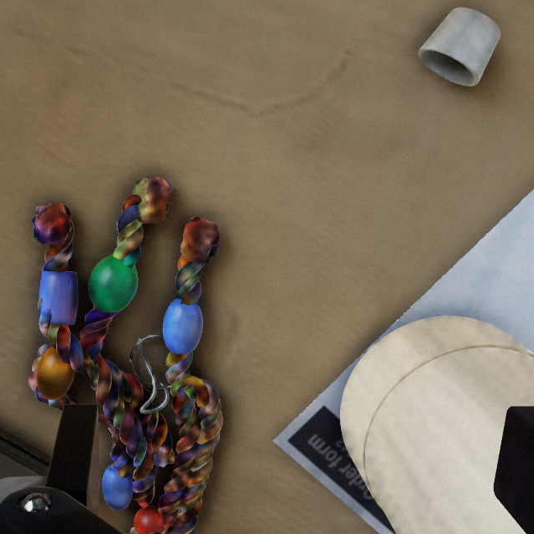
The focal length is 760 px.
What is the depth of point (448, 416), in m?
0.272
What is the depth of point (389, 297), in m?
0.348
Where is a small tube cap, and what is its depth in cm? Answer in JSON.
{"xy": [476, 37], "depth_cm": 29.0}
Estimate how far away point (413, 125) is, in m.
0.324
